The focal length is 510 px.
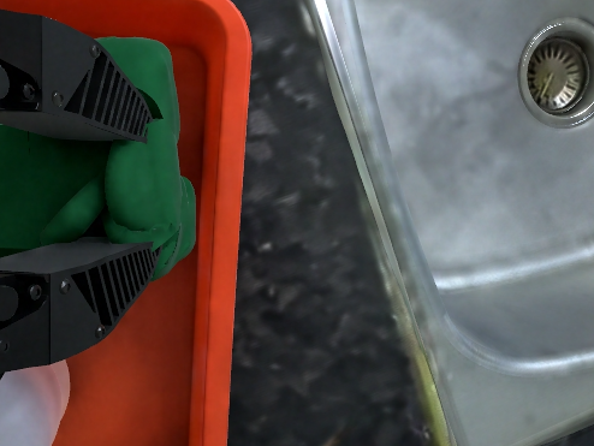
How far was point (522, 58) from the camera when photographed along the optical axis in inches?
20.72

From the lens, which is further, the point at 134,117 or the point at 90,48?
the point at 134,117

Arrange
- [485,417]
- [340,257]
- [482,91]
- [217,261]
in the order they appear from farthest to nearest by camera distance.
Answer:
[482,91], [485,417], [340,257], [217,261]

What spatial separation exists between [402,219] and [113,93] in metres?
0.210

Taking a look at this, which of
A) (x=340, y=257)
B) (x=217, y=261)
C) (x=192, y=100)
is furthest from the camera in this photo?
(x=340, y=257)

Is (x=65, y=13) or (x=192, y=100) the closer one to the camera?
(x=65, y=13)

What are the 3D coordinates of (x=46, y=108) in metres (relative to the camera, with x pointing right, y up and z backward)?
(-0.059, 0.027, -0.122)

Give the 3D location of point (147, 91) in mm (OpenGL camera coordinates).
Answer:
(-50, 44, -172)

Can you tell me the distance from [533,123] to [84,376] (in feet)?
1.602

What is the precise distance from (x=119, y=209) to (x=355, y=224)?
17.8 cm

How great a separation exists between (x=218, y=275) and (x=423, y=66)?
13.80 inches

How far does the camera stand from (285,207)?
1.003 feet

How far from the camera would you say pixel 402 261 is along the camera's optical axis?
1.058ft

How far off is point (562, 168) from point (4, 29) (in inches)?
21.99

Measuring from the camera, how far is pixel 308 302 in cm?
31.6

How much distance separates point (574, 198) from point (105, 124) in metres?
0.530

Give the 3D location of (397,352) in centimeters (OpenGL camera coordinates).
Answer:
(6.6, -8.5, -33.1)

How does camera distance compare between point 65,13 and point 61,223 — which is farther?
point 65,13

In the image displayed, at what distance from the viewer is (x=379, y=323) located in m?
0.326

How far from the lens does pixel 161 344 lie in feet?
0.994

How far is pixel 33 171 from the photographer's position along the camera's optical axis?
170 millimetres

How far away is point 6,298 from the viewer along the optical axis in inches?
4.30

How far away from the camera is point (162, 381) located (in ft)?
1.005
